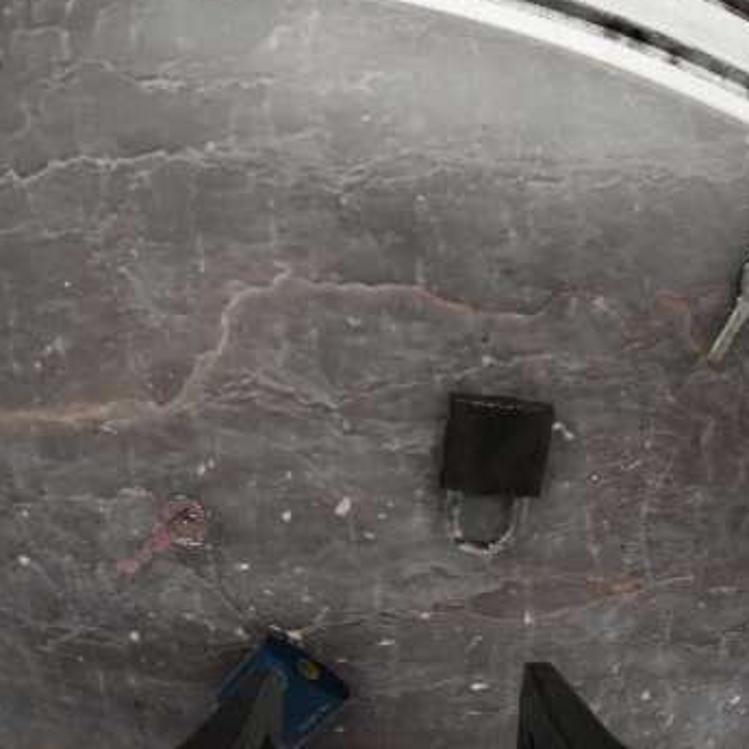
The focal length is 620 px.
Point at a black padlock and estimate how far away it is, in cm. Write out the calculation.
Position in the image: (480, 463)
Edge pixels: (441, 468), (542, 482)
Apparent size = sqrt((542 - 441)^2 + (482 - 468)^2) = 102 px
Physical size: about 3.1 cm
Distance = focal length * physical size / apparent size = 620 * 3.1 / 102 = 18.8 cm
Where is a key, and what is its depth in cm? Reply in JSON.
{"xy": [172, 513], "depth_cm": 19.8}
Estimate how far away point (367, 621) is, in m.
0.212
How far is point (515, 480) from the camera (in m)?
0.186
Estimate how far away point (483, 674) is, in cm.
21.9
